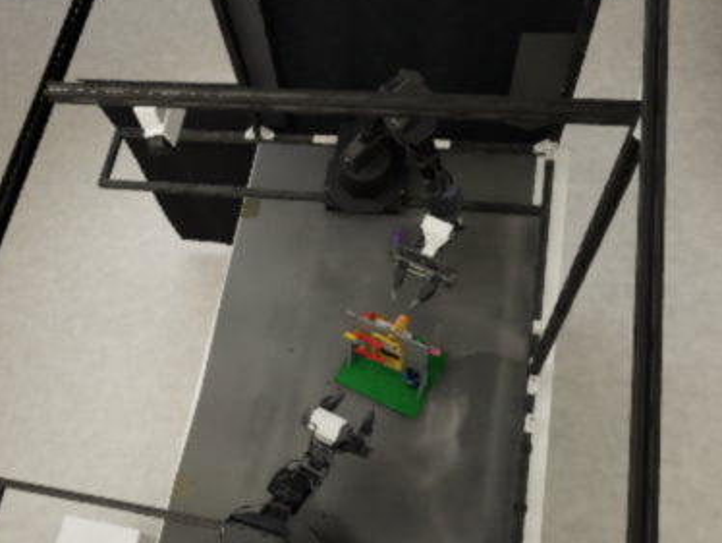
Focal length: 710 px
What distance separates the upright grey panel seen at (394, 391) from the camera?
The upright grey panel seen at (394, 391) has a depth from the camera of 1.58 m.
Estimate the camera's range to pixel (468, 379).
The estimated depth of pixel (468, 379) from the camera is 1.59 m.
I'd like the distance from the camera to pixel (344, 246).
The scene depth at pixel (344, 246) is 1.78 m.
